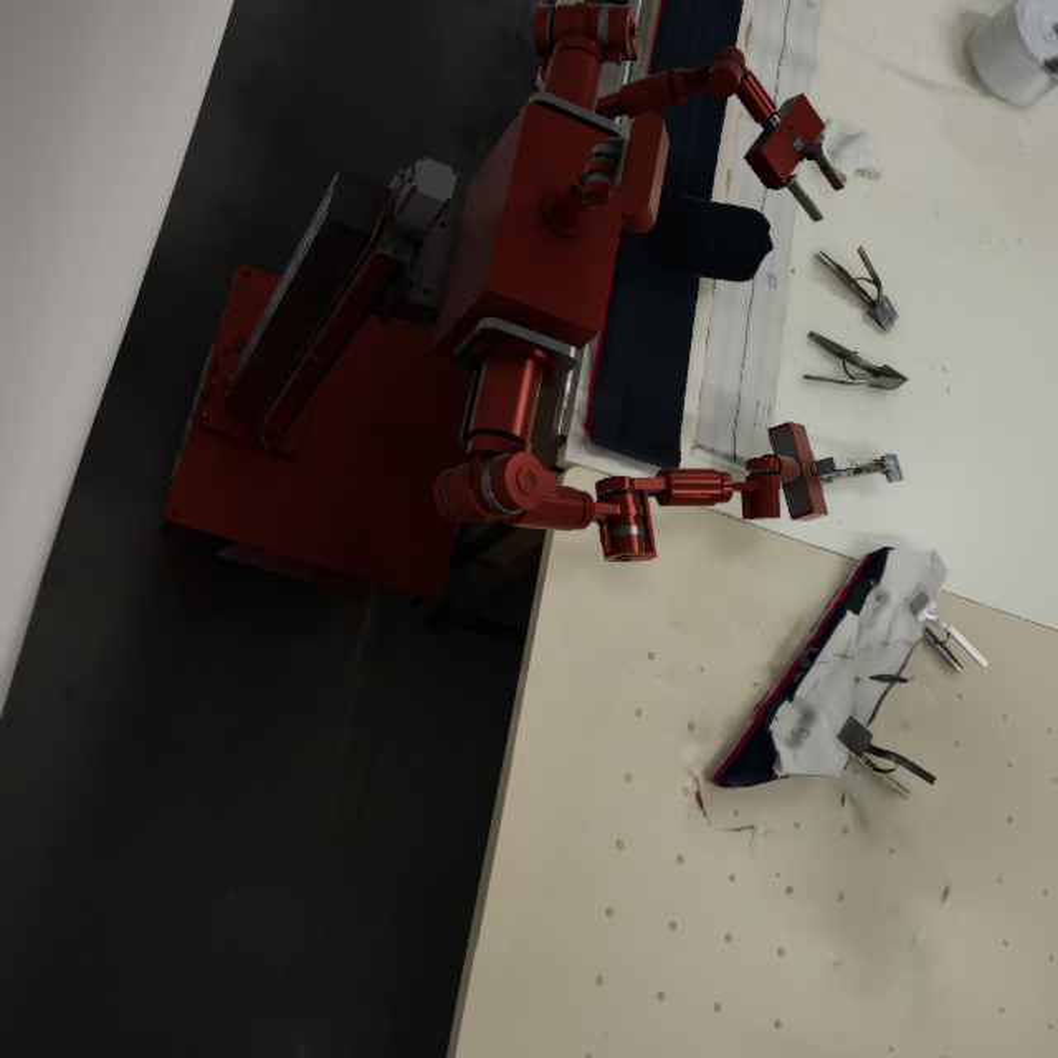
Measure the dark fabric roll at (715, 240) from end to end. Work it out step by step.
Actual span ≈ 21.0 cm
Endpoints: (655, 230), (771, 251)
Span in pixels = √((771 - 655)² + (251 - 230)²) = 118 px
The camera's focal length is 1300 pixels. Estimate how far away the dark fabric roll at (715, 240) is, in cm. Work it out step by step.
Depth = focal length × actual span / span in pixels = 1300 × 21.0 / 118 = 231.4 cm
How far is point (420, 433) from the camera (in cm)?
269.7
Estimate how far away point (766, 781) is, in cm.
212.5
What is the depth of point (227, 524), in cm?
248.9
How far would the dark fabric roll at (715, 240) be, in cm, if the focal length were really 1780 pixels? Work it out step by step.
Depth = focal length × actual span / span in pixels = 1780 × 21.0 / 118 = 316.8 cm
